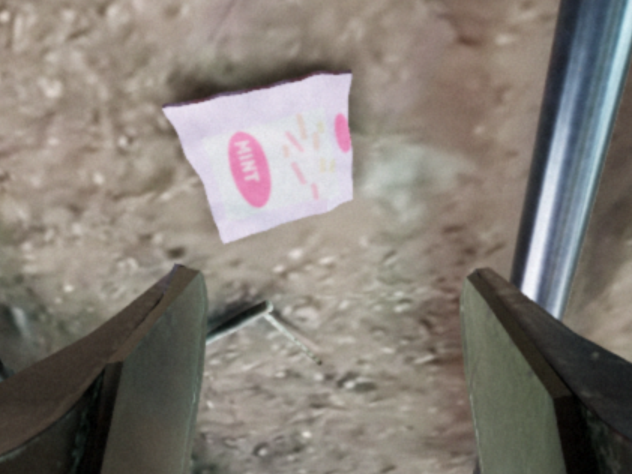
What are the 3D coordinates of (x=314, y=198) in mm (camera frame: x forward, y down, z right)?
(241, -12, -1)

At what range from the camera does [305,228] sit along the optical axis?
9.98 inches

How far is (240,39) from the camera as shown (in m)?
0.212

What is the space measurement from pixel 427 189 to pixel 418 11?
0.059m

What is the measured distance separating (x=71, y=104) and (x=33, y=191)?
0.114 feet

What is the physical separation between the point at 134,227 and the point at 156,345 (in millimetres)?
146

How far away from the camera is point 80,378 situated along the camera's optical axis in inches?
3.64

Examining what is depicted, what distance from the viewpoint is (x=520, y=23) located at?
0.685 ft

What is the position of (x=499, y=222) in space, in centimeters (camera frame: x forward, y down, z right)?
(25.3, -0.5, 5.8)

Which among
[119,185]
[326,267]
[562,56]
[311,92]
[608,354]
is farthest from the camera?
[326,267]

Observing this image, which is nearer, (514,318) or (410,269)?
(514,318)

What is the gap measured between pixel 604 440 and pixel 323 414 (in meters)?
0.242

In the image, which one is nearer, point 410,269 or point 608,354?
point 608,354

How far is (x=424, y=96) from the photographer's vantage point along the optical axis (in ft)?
0.729

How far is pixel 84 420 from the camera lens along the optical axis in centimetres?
8.8

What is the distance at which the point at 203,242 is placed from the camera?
256mm

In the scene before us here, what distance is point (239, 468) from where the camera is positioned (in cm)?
33.6
